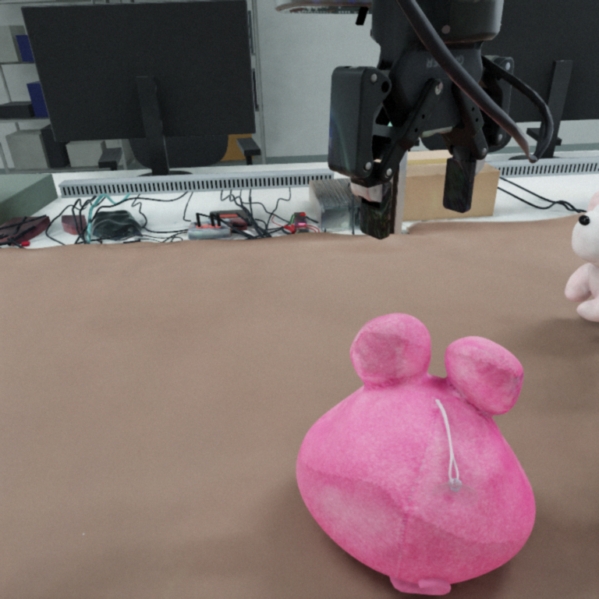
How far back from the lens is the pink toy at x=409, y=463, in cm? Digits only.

35.8

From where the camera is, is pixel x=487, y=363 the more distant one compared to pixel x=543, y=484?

no

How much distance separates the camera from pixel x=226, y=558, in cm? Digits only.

43.5

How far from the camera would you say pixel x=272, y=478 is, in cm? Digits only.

51.0

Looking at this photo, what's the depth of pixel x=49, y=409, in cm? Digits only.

61.4

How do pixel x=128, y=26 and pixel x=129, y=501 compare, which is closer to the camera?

pixel x=129, y=501

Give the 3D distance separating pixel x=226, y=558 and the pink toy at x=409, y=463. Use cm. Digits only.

19.4

